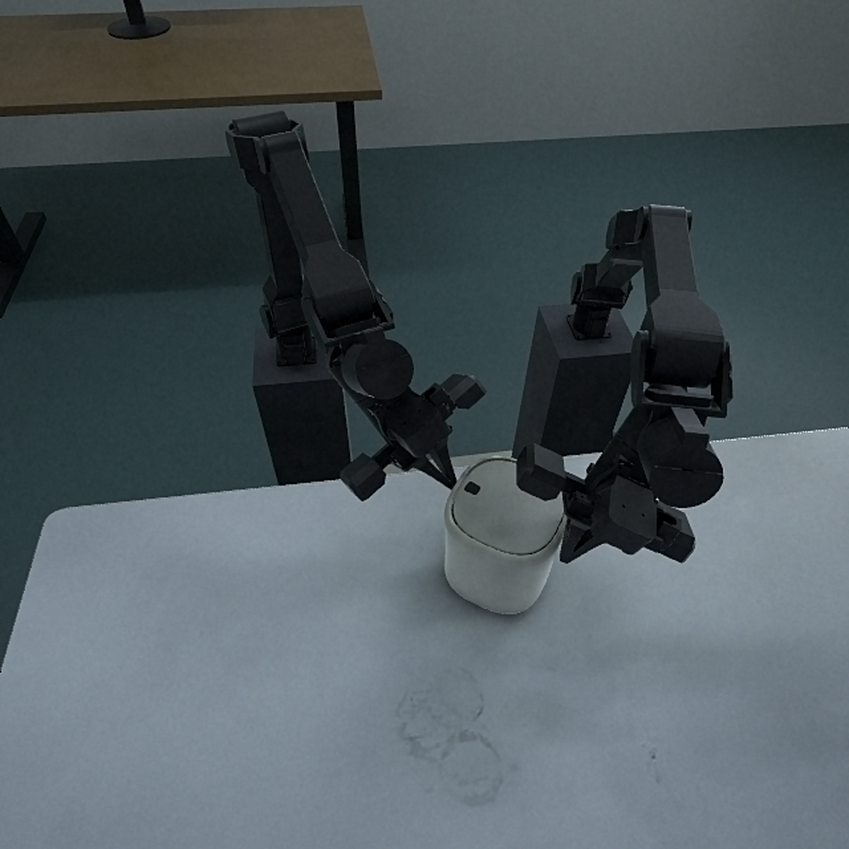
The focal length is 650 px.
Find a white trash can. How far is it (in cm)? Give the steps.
Pixel: (522, 594)
Endpoints: (444, 566), (545, 583)
Size in the image = sqrt((545 - 444)^2 + (583 - 566)^2) = 102 px
True size ≈ 11.8 cm
Depth = focal length * true size / size in the image = 650 * 11.8 / 102 = 75.2 cm
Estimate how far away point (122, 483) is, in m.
1.820
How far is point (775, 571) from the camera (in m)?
0.815
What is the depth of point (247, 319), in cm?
229.9
